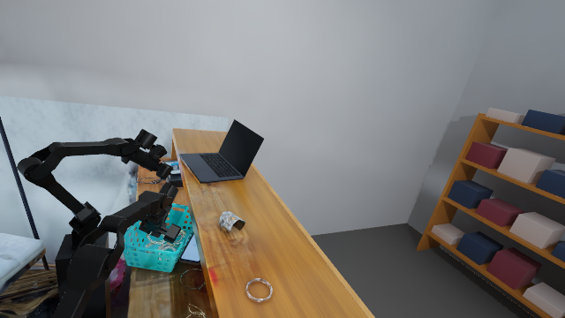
camera distance difference point <320, 91> vs the silver crinkled cuff at <226, 220> ... 1.40 m
est. distance the dark open laptop computer at <243, 148> to point <123, 156> ... 0.53 m
the thin dark pole at <31, 218>/point <97, 292> farther from lens ... the thin dark pole at <31, 218>
distance from camera to the dark open laptop computer at <243, 148> ... 1.34 m
distance point <30, 279> to the thin dark pole at <31, 218> ... 0.38 m
farther target (point <169, 223>, point <123, 156>) ... point <169, 223>
more remote of point <247, 71> and point <159, 226> ... point <247, 71>
point <30, 279> depth value ... 1.57 m
